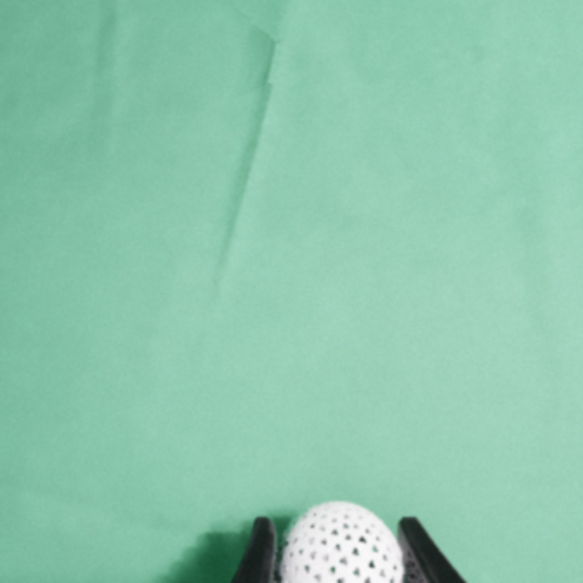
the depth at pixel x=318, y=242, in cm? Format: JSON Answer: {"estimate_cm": 18.5}
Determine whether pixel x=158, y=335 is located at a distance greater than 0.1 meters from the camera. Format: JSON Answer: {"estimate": true}
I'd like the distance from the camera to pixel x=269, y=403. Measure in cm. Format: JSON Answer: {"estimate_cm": 15.7}
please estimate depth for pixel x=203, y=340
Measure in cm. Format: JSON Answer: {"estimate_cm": 17.0}
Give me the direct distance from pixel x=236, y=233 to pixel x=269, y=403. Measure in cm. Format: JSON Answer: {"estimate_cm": 8.8}
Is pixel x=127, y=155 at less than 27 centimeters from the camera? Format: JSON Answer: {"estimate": true}
